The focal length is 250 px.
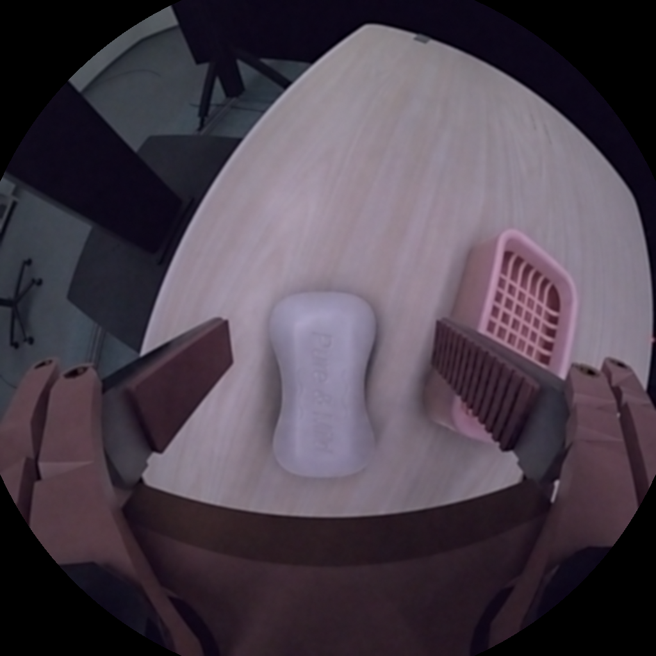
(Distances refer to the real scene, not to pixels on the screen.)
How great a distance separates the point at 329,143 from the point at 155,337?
0.583 feet

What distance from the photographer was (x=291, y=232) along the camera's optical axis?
0.14m

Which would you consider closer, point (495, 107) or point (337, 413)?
point (337, 413)

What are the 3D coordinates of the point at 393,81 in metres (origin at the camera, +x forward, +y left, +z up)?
(0.150, -0.065, 0.243)

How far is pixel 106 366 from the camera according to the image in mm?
738

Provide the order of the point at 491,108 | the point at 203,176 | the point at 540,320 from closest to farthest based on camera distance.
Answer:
the point at 540,320 → the point at 491,108 → the point at 203,176

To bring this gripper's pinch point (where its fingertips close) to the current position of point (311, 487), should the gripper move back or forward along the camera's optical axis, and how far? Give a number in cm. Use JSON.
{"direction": "forward", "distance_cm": 1.9}

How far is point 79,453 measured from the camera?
1.4 centimetres

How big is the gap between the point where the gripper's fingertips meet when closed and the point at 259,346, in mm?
47

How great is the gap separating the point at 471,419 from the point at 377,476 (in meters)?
0.07

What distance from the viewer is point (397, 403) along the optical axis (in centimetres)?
13.2

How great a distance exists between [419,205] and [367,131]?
0.07m

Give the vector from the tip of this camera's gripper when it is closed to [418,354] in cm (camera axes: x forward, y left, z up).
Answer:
(2.4, -4.9, -1.4)

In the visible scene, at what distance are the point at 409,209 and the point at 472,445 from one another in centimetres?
15.9

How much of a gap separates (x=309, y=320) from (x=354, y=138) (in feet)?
0.47

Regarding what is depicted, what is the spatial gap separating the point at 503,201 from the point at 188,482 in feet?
1.02

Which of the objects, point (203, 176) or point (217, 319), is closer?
point (217, 319)

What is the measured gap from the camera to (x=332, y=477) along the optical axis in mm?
129

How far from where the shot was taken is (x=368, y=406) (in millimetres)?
132

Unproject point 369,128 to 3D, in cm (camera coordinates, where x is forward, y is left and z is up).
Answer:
(14.4, -3.2, 15.2)

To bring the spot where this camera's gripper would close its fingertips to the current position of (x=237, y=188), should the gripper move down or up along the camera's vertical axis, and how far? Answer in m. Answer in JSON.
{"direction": "up", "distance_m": 0.095}

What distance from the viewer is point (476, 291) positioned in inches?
4.55

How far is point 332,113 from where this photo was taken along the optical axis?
0.476 ft

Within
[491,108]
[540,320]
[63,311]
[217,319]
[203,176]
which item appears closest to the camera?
[217,319]

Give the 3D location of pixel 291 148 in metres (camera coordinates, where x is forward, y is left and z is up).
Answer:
(0.142, 0.026, 0.127)

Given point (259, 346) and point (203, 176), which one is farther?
point (203, 176)

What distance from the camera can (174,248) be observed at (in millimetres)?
444
